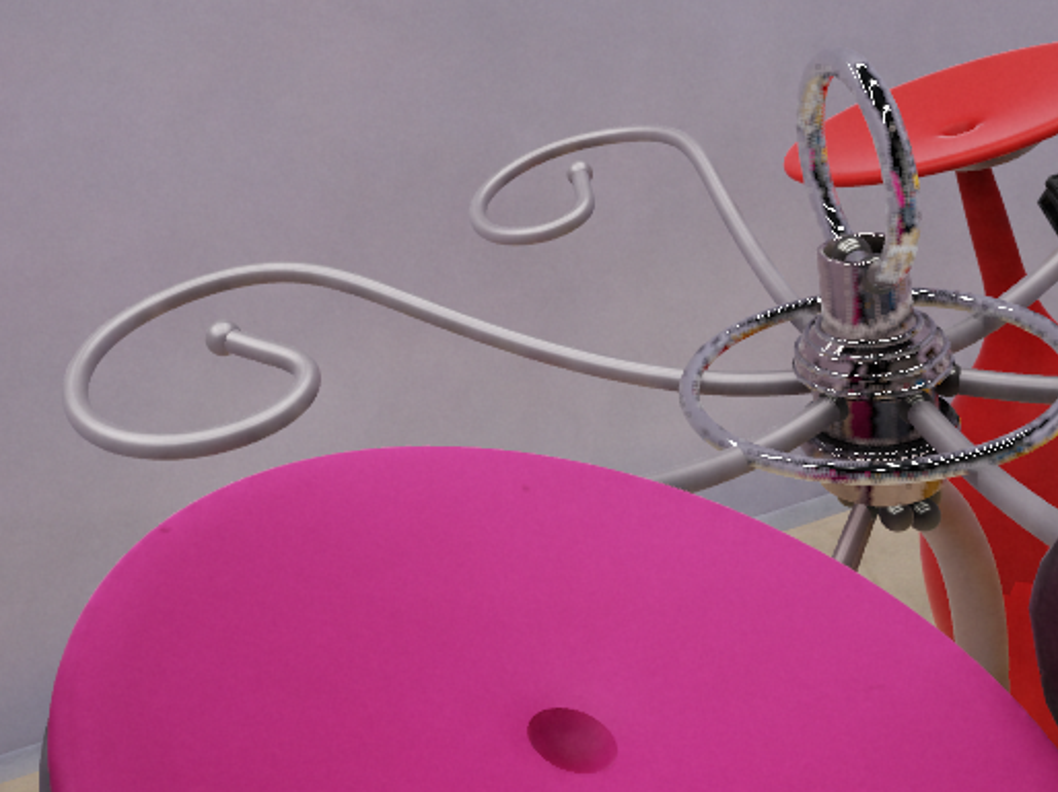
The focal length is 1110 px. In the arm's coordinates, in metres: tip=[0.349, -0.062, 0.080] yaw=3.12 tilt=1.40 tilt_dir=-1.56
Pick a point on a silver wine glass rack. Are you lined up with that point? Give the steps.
Silver wine glass rack: pixel (900, 478)
Spot straight below the gripper: (502, 622)
Error right in the image ≈ 0.049 m
Error up in the image ≈ 0.044 m
Image right, in the arm's axes = (cos(yaw), sin(yaw)) = (cos(3.12), sin(3.12)) = (-1.000, 0.022)
Image up, in the arm's axes = (-sin(yaw), cos(yaw)) = (-0.022, -1.000)
Move = error right × image right + error up × image up = 0.049 × (-1.000, 0.022) + 0.044 × (-0.022, -1.000) = (-0.050, -0.043) m
New position = tip + move = (0.349, -0.062) + (-0.050, -0.043) = (0.299, -0.105) m
Length of the move = √((-0.050)² + (-0.043)²) = 0.066 m
Lined up (within 0.02 m)? 0.066 ≥ 0.02, so no
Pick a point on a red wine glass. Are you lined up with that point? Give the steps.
Red wine glass: pixel (1021, 101)
Spot straight below the gripper: (502, 622)
Error right in the image ≈ 0.118 m
Error up in the image ≈ 0.157 m
Image right, in the arm's axes = (cos(yaw), sin(yaw)) = (cos(3.12), sin(3.12)) = (-1.000, 0.022)
Image up, in the arm's axes = (-sin(yaw), cos(yaw)) = (-0.022, -1.000)
Move = error right × image right + error up × image up = 0.118 × (-1.000, 0.022) + 0.157 × (-0.022, -1.000) = (-0.121, -0.154) m
New position = tip + move = (0.349, -0.062) + (-0.121, -0.154) = (0.228, -0.216) m
Length of the move = √((-0.121)² + (-0.154)²) = 0.196 m
Lined up (within 0.02 m)? 0.196 ≥ 0.02, so no
